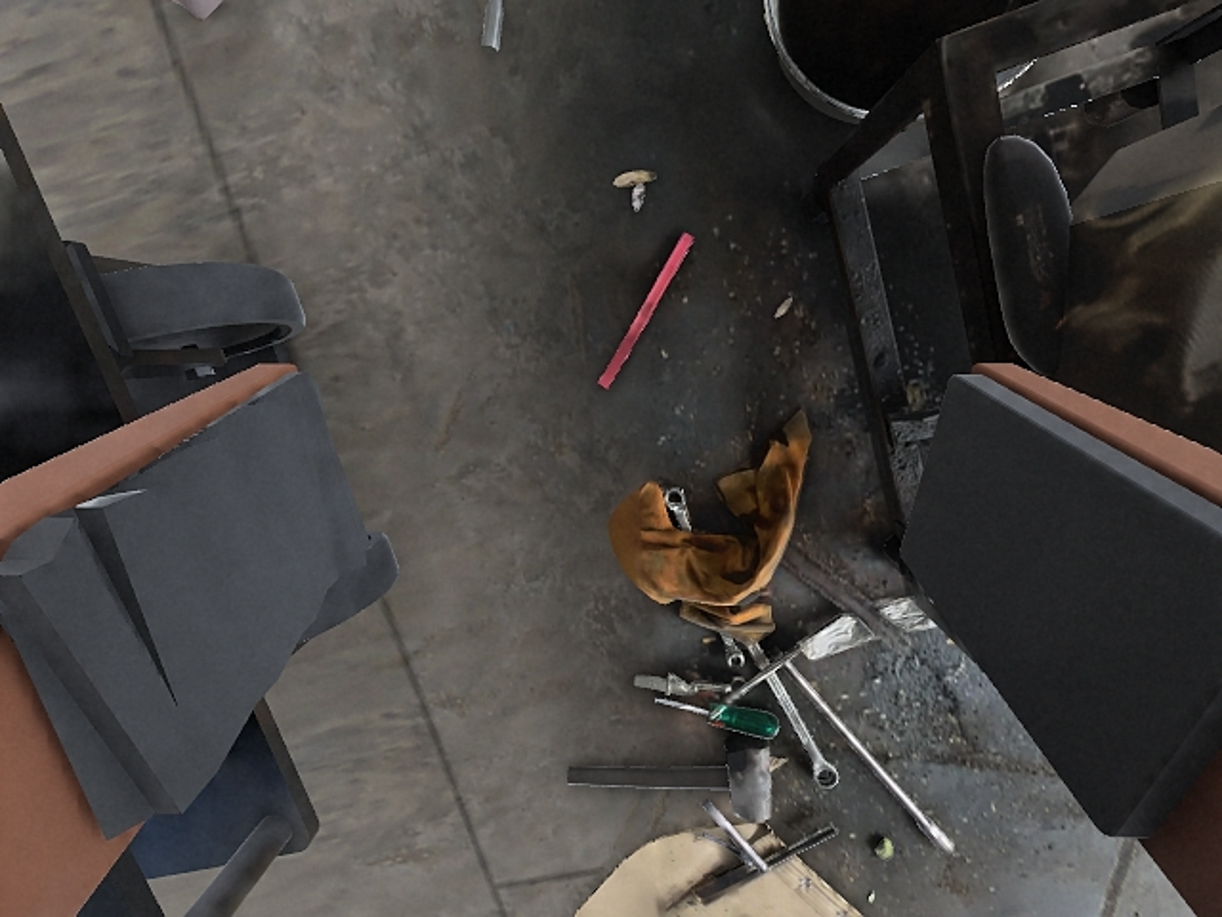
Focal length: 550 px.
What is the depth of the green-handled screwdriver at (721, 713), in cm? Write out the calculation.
Real size: about 13.6 cm
Edges: (655, 697), (778, 728)
Size in pixels = sqrt((778 - 655)^2 + (728 - 697)^2) = 127 px
Distance = focal length * real size / size in pixels = 550 * 13.6 / 127 = 58.9 cm
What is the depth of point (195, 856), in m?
0.34
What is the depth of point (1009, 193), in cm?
25.4
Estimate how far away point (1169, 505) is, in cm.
3.7
